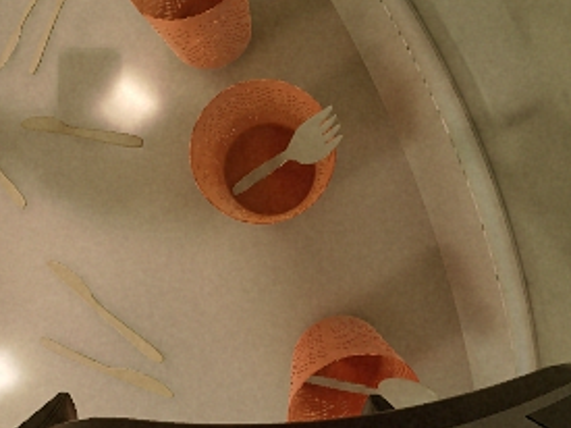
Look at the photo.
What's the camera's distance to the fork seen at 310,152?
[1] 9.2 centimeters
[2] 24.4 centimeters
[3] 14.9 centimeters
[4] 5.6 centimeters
[2] 24.4 centimeters
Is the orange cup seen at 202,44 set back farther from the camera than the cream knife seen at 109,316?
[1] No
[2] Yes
[1] No
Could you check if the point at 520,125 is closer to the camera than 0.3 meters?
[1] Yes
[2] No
[1] Yes
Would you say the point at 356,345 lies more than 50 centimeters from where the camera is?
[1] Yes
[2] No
[2] No
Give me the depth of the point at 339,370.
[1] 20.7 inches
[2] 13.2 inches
[2] 13.2 inches
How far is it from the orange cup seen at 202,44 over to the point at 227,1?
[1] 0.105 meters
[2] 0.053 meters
[2] 0.053 meters
